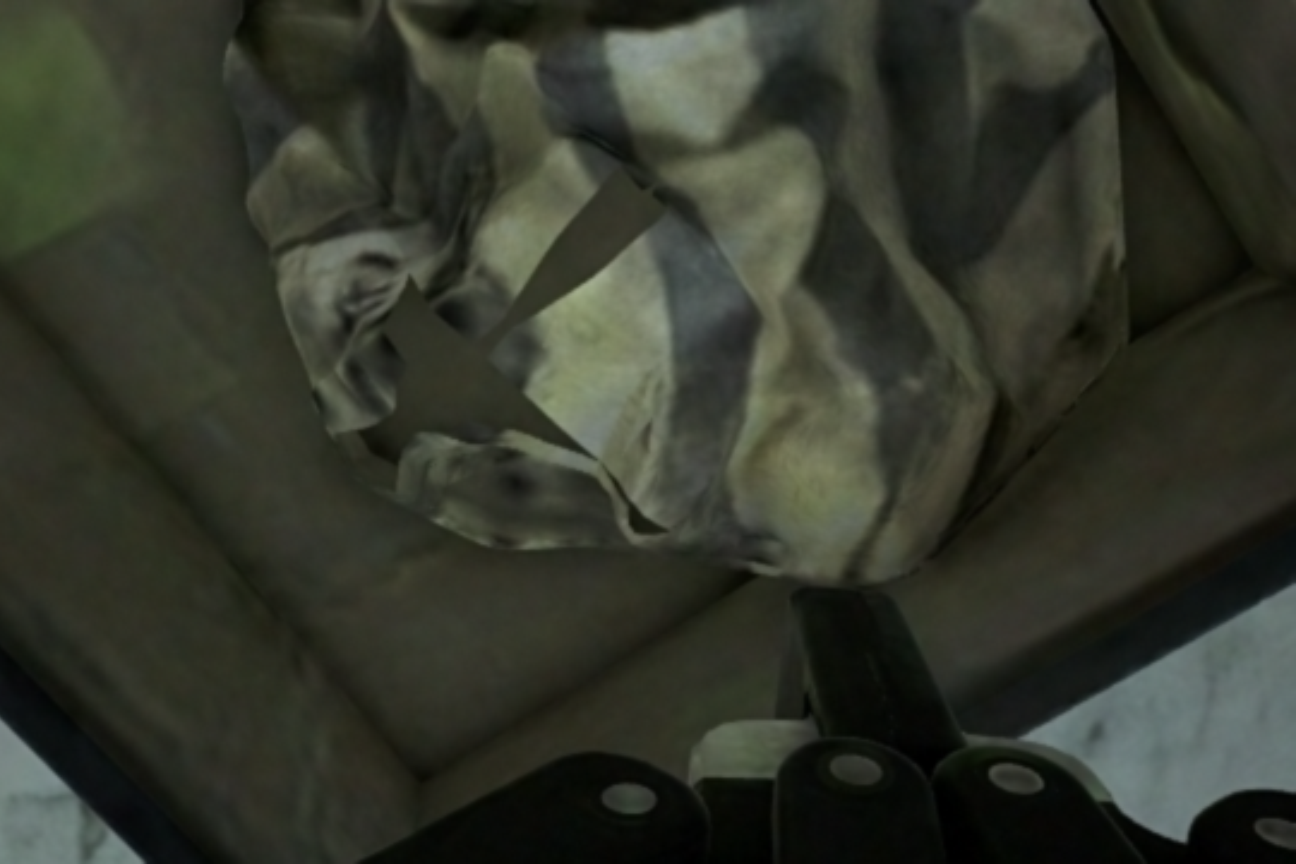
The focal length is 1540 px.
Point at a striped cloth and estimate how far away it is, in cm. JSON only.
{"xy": [850, 157], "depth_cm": 33.3}
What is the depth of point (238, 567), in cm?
42.1
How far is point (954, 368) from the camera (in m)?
0.325
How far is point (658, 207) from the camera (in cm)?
38.7
